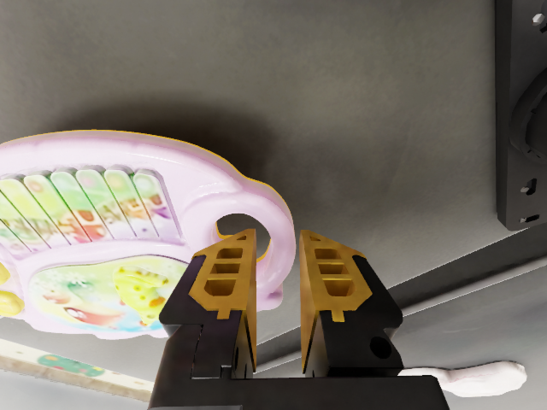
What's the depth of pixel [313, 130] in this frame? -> About 174 mm from the camera.
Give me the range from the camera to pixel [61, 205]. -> Close to 127 mm.
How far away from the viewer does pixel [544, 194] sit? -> Maybe 189 mm.
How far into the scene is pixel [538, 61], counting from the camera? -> Somewhere near 135 mm.
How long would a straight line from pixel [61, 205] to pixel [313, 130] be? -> That's roughly 142 mm.
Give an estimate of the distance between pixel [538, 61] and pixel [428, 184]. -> Straight line: 89 mm.
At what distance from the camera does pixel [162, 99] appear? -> It's roughly 160 mm from the lens.
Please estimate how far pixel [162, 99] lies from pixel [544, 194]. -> 263 mm or so.
